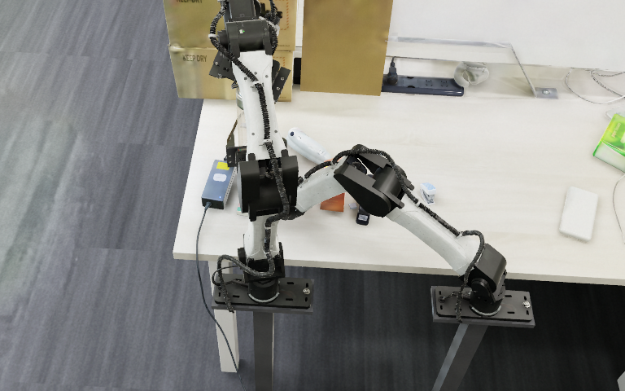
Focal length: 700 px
which farther the spot at pixel (120, 48) vs the white power bank at (574, 206): the spot at pixel (120, 48)
depth of the black power adapter at (220, 194): 1.61 m
far object the black power strip at (450, 85) vs the spot at pixel (226, 251): the black power strip at (450, 85)
more distant: the metal bracket at (552, 94) or the spot at pixel (88, 59): the spot at pixel (88, 59)
deeper of the spot at pixel (607, 51) and the spot at pixel (78, 56): the spot at pixel (78, 56)
